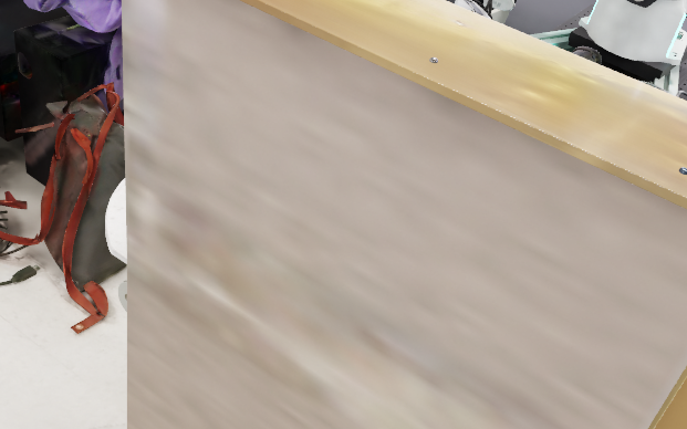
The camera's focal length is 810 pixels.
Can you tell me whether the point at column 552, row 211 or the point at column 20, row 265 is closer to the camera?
point at column 552, row 211

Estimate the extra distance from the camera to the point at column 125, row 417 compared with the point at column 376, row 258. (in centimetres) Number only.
75.0

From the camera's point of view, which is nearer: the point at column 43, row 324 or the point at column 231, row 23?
point at column 231, row 23

